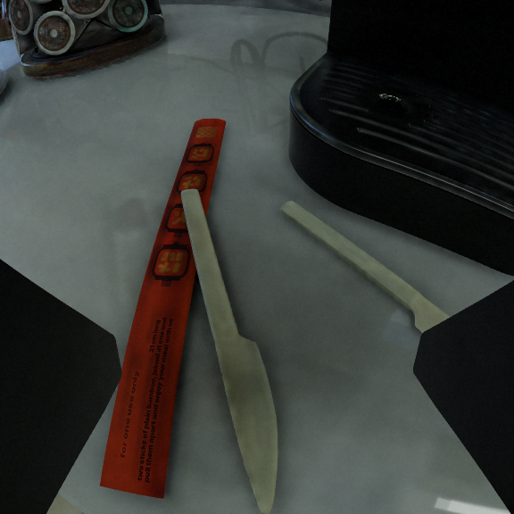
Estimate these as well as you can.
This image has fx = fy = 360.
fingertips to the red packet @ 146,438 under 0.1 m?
yes
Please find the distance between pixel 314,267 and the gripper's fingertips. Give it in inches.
Pixel 314,267 is 3.4 in away.
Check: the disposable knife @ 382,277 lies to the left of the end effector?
no
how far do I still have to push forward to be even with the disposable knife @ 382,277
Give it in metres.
I'd say 0.072 m.
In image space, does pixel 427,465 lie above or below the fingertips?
Pixel 427,465 appears below the fingertips in the image.
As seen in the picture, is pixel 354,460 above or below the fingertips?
In the picture, pixel 354,460 is below the fingertips.
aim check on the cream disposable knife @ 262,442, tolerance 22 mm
no
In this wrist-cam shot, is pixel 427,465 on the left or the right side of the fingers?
The answer is right.
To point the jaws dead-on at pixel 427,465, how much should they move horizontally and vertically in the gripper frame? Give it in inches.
It's 2.4 in right and 2.3 in down.
